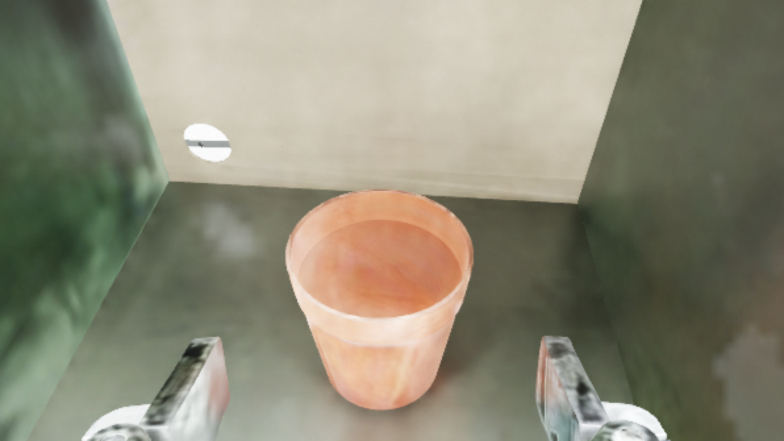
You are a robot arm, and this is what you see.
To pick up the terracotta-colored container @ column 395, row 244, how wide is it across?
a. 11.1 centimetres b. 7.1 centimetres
b.
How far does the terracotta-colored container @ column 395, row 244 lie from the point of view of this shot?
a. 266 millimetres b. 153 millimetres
a.
